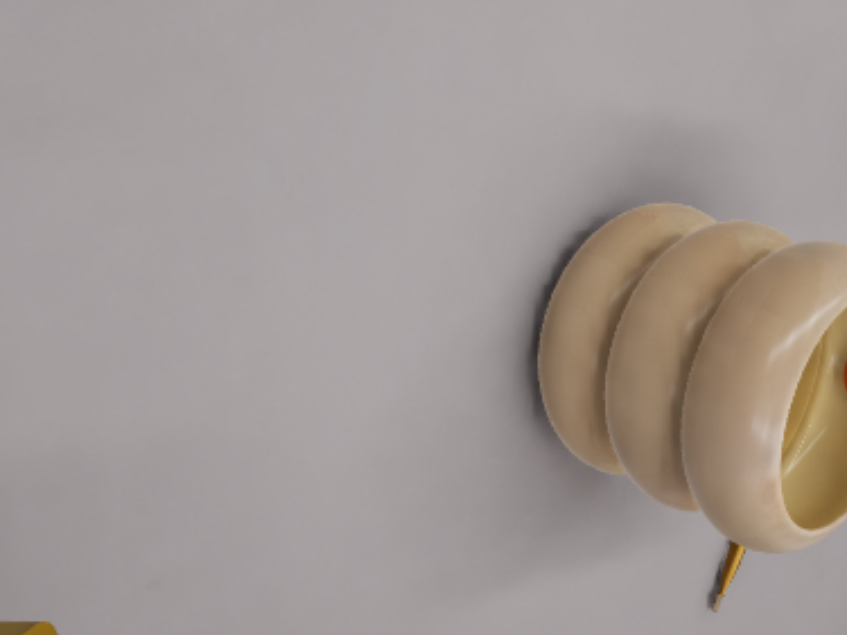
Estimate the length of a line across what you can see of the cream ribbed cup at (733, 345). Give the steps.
True size ≈ 9.9 cm
Opposite edges: (656, 501), (788, 237)
Size in the image = √((788 - 656)² + (501 - 237)²) = 295 px
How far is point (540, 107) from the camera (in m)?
0.333
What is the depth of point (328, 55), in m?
0.274
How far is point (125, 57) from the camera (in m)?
0.237
